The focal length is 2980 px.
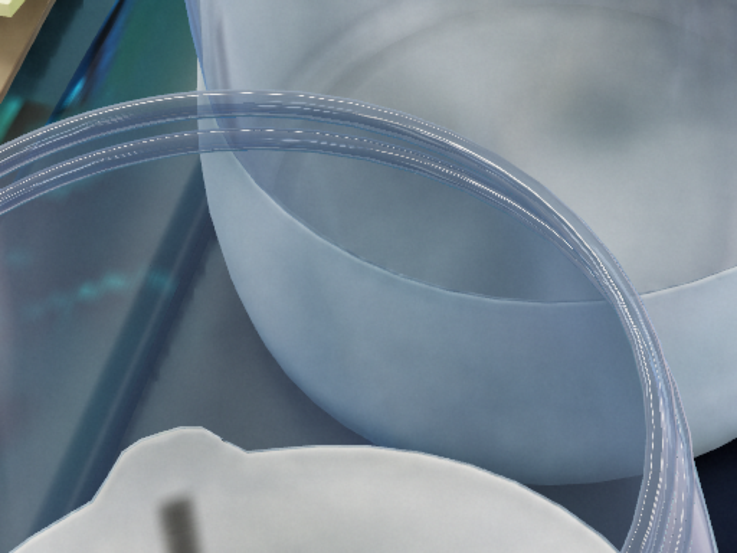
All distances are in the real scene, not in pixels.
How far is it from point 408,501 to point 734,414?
94 millimetres

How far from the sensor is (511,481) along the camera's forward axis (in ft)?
1.94

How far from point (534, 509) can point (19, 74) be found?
23.5 cm

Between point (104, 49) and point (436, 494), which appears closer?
point (436, 494)

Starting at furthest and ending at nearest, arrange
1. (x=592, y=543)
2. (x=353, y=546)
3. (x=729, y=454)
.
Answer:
(x=729, y=454)
(x=353, y=546)
(x=592, y=543)

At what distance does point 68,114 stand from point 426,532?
18.5 centimetres

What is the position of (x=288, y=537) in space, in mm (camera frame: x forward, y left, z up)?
(625, 17, -55)

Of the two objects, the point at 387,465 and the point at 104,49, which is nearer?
the point at 387,465

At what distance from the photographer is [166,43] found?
0.76 metres

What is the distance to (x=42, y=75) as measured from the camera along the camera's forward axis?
2.505ft

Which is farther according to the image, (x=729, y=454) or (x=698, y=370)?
(x=729, y=454)

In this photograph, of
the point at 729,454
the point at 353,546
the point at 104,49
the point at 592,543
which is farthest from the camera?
the point at 104,49

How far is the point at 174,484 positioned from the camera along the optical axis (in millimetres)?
602

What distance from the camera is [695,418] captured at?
65.8 centimetres

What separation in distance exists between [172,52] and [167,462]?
0.19 meters

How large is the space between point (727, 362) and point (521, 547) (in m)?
0.07

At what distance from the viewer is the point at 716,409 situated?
2.163 ft

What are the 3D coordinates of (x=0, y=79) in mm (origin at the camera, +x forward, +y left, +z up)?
(759, 94, 50)

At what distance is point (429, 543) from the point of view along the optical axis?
2.033 feet

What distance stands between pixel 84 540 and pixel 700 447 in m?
0.15

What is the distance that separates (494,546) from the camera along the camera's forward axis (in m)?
0.61

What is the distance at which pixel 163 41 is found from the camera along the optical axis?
0.76m

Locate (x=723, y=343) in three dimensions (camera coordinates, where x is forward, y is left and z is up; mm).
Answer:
(640, -76, -14)
